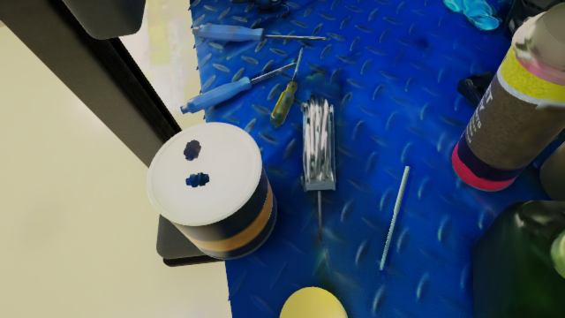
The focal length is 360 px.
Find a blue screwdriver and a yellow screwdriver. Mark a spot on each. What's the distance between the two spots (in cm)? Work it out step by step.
Blue screwdriver: at (208, 33), depth: about 51.9 cm
Yellow screwdriver: at (281, 104), depth: about 43.3 cm
Gap in the image plane: about 15.9 cm
Depth gap = 51.9 - 43.3 = 8.6 cm
Straight-line distance = sqrt(gap in the image plane^2 + depth gap^2) = sqrt(15.9^2 + 8.6^2) = 18.1 cm
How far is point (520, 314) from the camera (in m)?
0.239
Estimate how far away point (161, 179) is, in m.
0.313
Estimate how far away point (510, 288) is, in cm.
25.2
